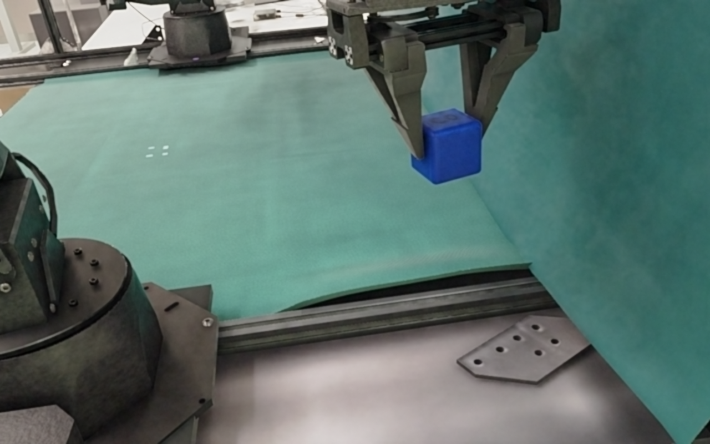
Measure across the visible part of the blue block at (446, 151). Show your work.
True size ~ 5.5 cm
Edge pixels: (446, 110), (446, 182)
Size in the image = 182 - 110 = 72 px
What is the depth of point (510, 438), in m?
0.377
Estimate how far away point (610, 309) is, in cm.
40.8
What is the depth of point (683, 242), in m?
0.345
